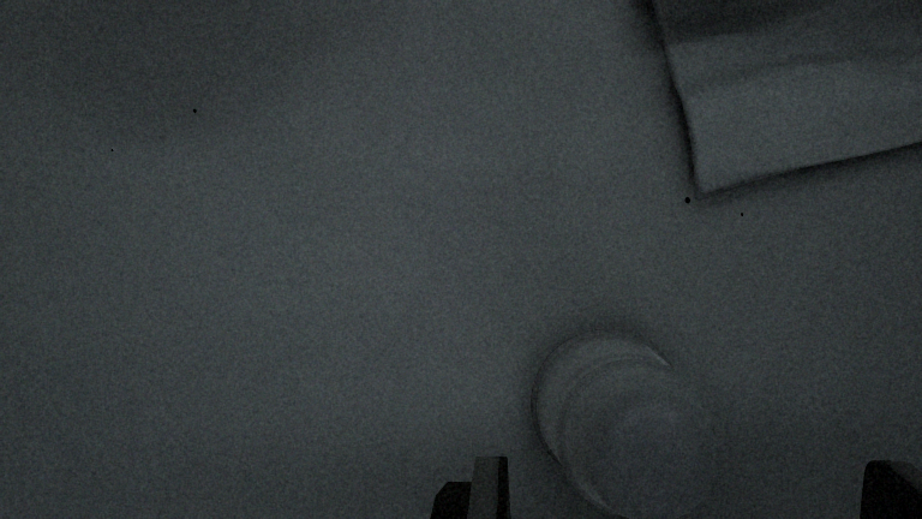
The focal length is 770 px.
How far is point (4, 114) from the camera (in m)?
0.246
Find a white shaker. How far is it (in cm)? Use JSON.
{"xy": [612, 389], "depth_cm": 17.3}
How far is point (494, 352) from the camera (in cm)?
23.5
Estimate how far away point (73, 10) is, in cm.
24.6
